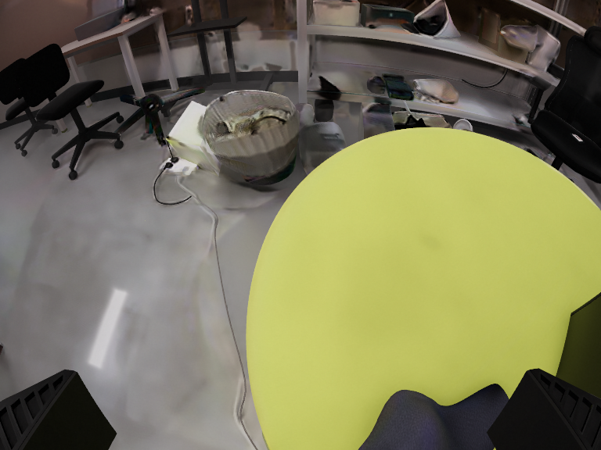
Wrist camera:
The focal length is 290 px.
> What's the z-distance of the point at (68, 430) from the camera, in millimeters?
39 millimeters
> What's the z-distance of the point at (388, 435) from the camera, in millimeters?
142 millimeters
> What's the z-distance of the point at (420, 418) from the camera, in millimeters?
138 millimeters
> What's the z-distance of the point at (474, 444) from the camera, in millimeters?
141 millimeters
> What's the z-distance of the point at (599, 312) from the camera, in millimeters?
165 millimeters
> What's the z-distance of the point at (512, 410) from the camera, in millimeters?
49 millimeters
